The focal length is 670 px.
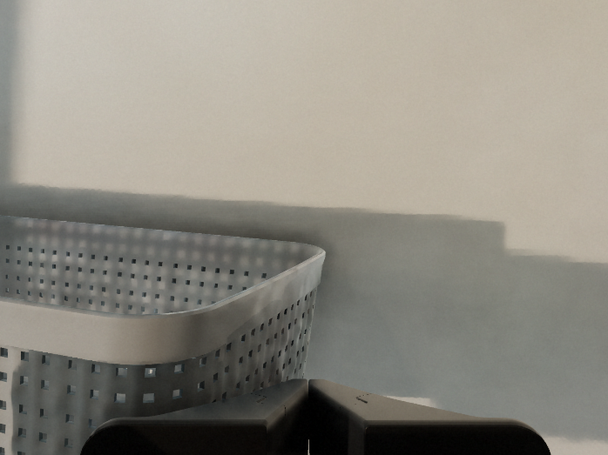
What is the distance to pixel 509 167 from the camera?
0.186 m

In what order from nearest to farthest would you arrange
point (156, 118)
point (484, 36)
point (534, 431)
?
point (534, 431)
point (484, 36)
point (156, 118)

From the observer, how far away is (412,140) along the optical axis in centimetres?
19.2

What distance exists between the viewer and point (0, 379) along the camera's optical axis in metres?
0.133

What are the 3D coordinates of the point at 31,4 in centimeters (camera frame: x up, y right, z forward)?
(7.2, -8.8, 21.1)

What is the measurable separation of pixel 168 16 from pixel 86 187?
7.6cm

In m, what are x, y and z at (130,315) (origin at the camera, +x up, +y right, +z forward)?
(-0.016, -0.031, 0.120)

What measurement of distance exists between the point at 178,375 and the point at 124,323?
1.5 centimetres

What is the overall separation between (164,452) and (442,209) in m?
0.120

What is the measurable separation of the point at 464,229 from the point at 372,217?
28mm

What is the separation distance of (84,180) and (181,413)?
0.148m

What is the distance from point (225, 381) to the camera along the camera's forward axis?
0.142 meters

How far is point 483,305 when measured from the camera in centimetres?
21.0

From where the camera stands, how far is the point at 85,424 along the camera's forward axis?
12.7cm

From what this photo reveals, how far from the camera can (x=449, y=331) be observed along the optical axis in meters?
0.219

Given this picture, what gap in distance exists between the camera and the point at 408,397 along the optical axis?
238 millimetres

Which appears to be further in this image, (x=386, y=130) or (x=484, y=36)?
(x=386, y=130)

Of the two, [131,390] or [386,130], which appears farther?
[386,130]

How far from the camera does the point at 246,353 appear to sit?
0.149 m

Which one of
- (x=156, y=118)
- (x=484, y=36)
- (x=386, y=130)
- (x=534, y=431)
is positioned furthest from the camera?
(x=156, y=118)

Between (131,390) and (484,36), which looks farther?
(484,36)

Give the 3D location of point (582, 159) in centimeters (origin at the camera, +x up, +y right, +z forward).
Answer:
(1.8, 7.5, 17.9)

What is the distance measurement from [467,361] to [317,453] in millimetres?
87
